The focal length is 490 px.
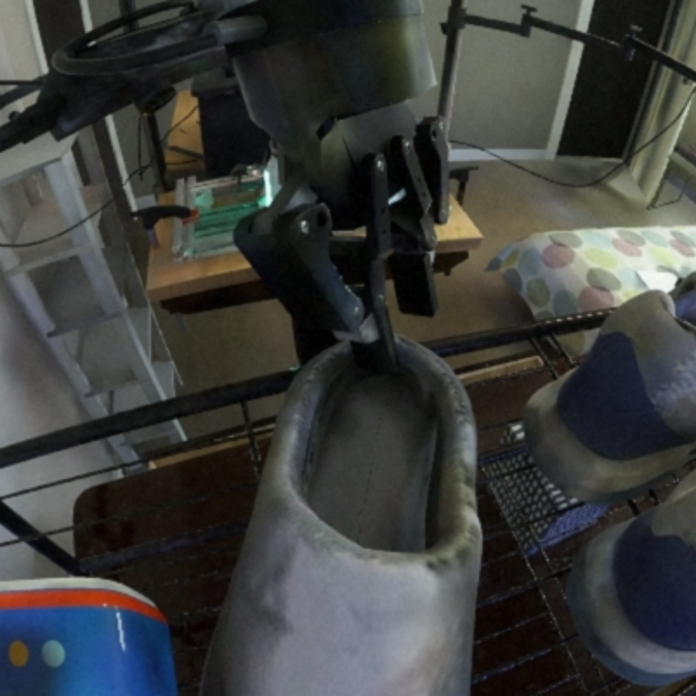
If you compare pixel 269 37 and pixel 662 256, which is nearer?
pixel 269 37

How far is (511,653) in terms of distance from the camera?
42.9 cm

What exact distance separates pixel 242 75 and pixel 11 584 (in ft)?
0.66

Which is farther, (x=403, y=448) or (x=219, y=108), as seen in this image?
(x=219, y=108)

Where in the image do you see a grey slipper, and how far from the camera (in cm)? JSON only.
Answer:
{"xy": [348, 660], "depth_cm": 11.1}

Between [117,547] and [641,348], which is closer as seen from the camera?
[641,348]

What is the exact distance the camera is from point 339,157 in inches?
6.87

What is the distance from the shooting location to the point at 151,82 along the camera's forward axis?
0.598 feet

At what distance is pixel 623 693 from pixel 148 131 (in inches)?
48.57

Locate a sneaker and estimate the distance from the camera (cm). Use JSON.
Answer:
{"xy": [674, 577], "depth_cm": 13.0}

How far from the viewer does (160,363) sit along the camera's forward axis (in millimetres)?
1592

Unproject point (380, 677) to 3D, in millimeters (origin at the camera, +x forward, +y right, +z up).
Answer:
(109, 8, -86)

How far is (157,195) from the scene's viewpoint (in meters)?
1.03

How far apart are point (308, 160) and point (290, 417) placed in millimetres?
105

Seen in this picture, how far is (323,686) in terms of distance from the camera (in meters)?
0.11

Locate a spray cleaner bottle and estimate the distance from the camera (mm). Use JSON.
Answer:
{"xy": [84, 676], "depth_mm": 115}

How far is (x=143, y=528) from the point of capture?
1.762 ft

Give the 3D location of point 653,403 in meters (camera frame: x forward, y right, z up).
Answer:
(0.180, 0.129, -0.019)

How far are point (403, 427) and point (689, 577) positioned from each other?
0.500 feet

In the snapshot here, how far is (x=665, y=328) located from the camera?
0.17 m
